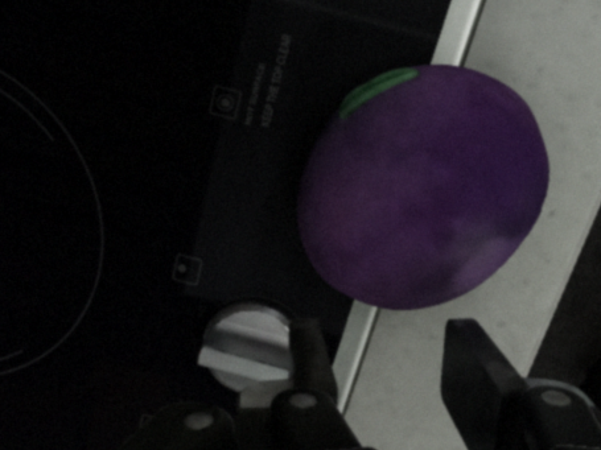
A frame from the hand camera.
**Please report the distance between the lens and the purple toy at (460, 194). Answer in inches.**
8.1 in

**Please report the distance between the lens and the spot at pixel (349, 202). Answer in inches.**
8.4 in

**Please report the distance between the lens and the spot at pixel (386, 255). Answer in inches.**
8.4 in

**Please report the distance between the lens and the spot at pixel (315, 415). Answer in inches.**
4.7 in

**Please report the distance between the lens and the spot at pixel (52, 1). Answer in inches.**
10.2 in

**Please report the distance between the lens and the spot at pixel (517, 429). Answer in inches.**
5.1 in

